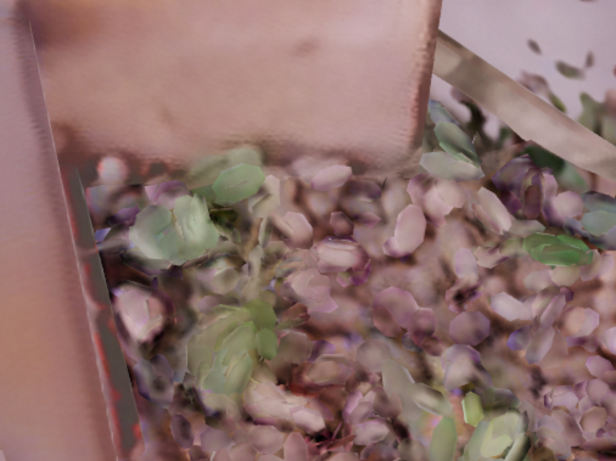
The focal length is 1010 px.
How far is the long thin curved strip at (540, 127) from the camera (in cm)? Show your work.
Physical span ≈ 2.0 cm
Edge pixels: (532, 140), (554, 107)
Apparent span = sqrt((554 - 532)^2 + (140 - 107)^2) = 40 px
Depth = focal length * physical span / apparent span = 1010 * 2.0 / 40 = 50.5 cm
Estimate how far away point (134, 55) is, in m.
0.41
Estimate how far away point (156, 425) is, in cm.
41.4
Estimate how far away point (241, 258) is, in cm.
44.3
